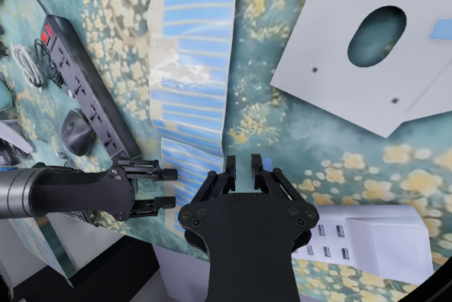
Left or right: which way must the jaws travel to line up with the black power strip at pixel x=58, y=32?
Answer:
left
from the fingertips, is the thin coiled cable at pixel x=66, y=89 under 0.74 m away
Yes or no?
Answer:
yes
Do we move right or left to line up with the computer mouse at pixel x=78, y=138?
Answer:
left
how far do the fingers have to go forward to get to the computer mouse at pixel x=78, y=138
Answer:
around 0.138 m
